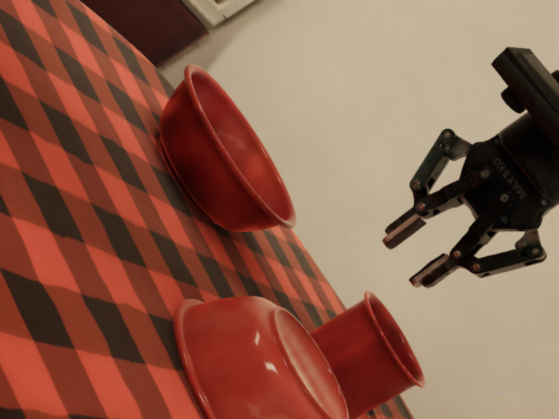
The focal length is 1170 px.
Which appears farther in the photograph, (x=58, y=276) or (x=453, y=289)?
(x=453, y=289)

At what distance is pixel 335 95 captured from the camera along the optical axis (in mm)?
1620

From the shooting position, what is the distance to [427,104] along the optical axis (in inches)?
61.07

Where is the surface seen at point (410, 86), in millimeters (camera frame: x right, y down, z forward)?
(175, -165, 1574)

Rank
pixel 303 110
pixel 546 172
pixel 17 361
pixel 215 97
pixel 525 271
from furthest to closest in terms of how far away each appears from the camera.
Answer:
pixel 303 110, pixel 525 271, pixel 215 97, pixel 546 172, pixel 17 361

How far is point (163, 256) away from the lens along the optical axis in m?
0.82

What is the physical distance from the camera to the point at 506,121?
149.2cm

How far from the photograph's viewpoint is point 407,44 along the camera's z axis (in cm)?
160.1

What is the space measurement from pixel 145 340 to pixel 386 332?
360 mm

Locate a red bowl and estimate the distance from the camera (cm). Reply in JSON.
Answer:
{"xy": [248, 177], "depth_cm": 105.9}

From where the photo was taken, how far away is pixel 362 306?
96.0 cm

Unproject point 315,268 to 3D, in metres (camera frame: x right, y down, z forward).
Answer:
(0.039, 0.064, 1.262)

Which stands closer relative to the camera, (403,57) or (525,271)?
(525,271)

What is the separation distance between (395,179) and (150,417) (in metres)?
0.93

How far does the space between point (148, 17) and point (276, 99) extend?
0.22 metres

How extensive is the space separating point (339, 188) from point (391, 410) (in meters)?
0.43

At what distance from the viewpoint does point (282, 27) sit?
170.6 cm

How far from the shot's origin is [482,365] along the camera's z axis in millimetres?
1382
